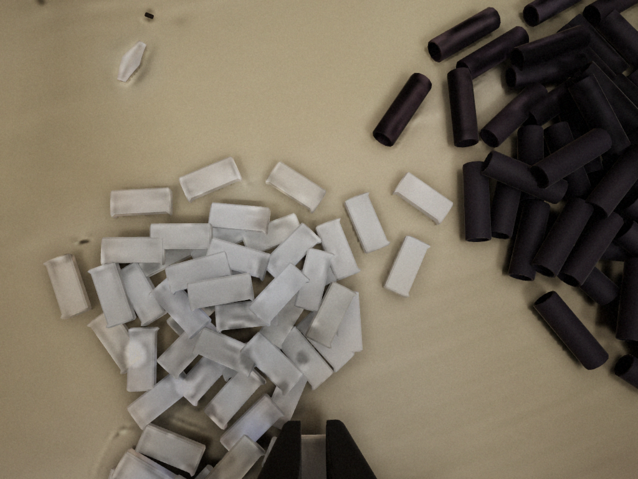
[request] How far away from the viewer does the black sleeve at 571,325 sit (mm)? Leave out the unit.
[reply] 124
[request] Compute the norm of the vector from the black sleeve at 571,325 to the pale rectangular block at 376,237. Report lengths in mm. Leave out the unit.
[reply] 53
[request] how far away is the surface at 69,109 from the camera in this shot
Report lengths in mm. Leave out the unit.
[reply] 133
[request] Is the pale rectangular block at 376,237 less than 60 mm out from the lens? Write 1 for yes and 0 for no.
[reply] 0
